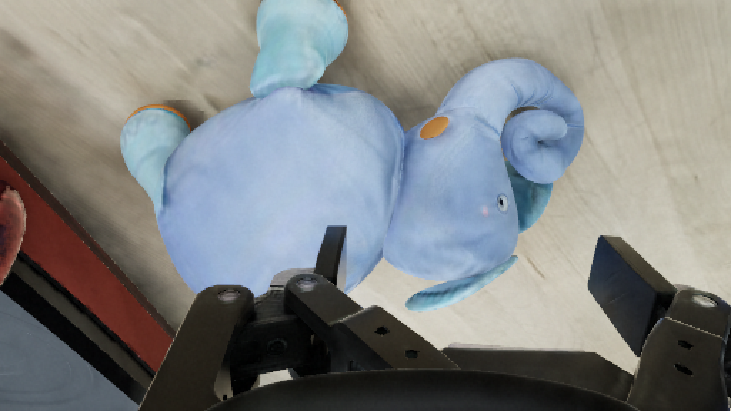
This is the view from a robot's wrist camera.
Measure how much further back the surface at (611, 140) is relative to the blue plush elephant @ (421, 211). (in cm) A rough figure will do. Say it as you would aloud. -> Nine centimetres
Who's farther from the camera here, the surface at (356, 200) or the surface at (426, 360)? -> The surface at (356, 200)
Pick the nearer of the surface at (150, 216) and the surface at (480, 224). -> The surface at (480, 224)
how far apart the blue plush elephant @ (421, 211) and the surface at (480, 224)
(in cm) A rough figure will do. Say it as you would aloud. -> Three centimetres
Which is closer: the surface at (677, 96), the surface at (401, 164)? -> The surface at (401, 164)
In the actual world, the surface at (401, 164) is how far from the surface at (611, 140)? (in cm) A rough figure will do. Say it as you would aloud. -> Eighteen centimetres
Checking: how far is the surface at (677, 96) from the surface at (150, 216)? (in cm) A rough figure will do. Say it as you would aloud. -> Thirty-eight centimetres
